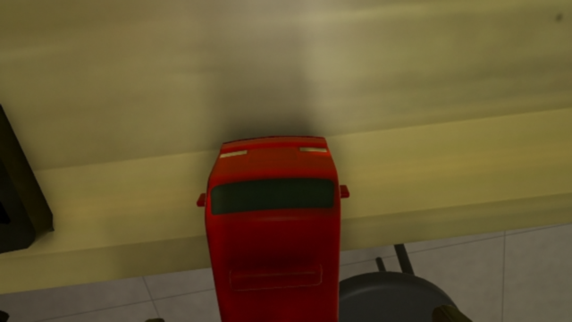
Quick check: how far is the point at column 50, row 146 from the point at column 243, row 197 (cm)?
8.9
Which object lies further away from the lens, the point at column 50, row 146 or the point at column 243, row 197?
point at column 50, row 146
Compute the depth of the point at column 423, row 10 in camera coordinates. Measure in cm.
10.9
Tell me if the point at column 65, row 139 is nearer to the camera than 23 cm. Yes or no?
Yes.
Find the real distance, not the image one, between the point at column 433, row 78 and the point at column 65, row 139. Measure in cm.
14.5
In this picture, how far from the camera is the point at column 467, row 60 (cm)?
11.4
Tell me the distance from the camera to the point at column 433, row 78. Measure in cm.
11.6
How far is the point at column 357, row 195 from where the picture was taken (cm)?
13.0
